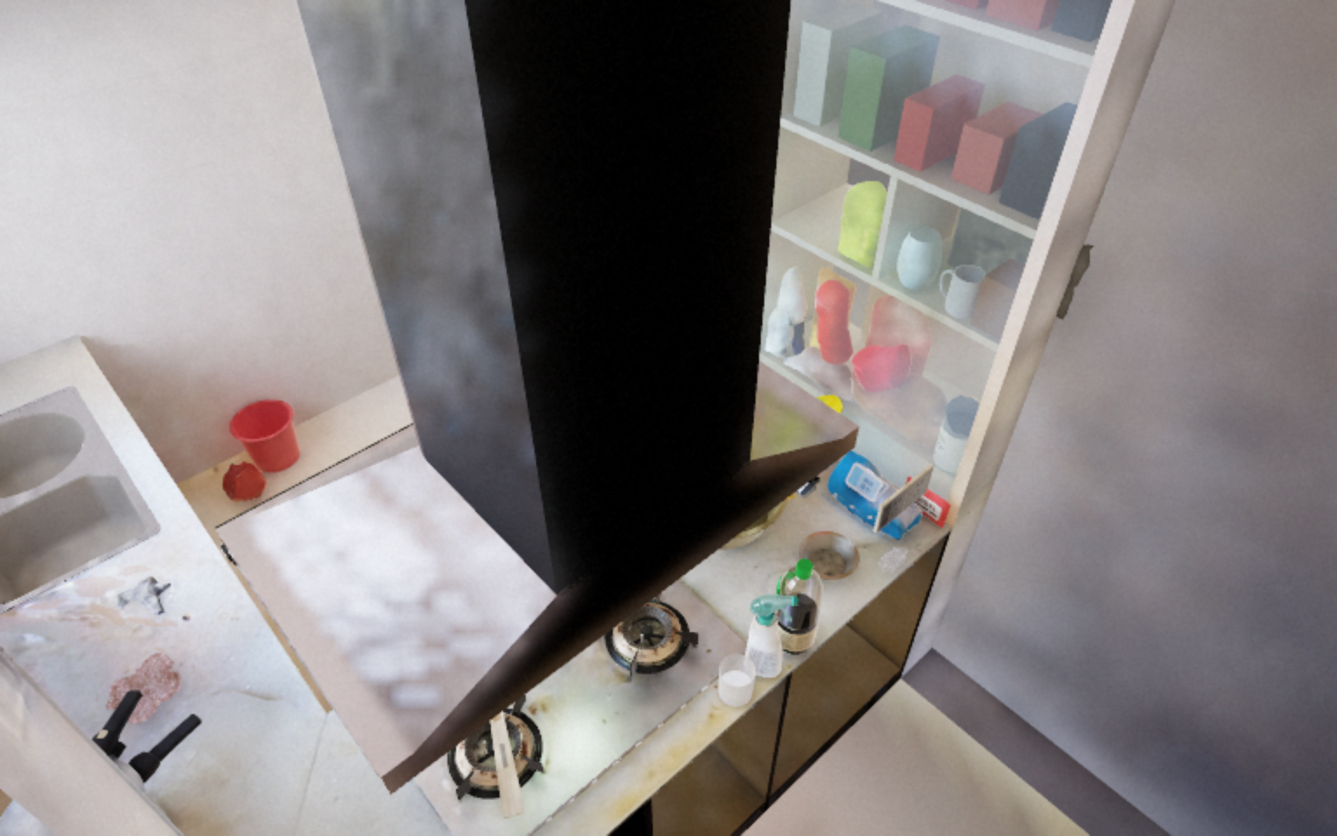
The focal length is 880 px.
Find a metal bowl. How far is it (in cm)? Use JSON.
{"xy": [833, 546], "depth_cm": 216.2}
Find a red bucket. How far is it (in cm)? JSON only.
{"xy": [277, 434], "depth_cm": 324.4}
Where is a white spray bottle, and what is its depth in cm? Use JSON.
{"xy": [765, 645], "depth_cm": 183.2}
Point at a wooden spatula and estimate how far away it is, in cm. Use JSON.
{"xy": [502, 749], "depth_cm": 175.1}
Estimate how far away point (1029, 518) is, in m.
2.237
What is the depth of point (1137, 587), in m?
2.082
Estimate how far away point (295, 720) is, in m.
1.850
